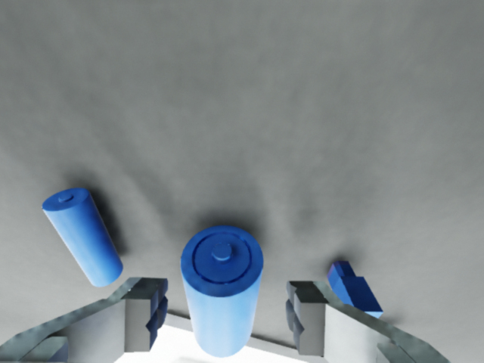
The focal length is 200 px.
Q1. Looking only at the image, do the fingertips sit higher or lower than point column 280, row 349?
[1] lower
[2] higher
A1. 2

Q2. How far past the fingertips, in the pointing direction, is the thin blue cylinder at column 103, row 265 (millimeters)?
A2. 8 mm

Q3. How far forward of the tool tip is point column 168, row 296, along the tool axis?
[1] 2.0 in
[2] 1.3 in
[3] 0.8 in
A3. 1

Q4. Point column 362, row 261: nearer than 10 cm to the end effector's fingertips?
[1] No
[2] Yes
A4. 2

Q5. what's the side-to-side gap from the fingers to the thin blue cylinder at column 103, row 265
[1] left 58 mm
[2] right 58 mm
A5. 1

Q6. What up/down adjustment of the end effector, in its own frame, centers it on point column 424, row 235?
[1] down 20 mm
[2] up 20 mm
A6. 2

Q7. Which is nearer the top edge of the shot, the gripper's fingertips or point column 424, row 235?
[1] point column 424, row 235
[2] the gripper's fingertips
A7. 1

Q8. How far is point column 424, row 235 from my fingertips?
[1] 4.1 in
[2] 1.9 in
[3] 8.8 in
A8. 1

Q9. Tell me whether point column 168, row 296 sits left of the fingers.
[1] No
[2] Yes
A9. 2

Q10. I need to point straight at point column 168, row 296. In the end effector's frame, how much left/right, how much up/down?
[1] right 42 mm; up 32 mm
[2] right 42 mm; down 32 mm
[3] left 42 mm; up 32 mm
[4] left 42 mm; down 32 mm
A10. 4

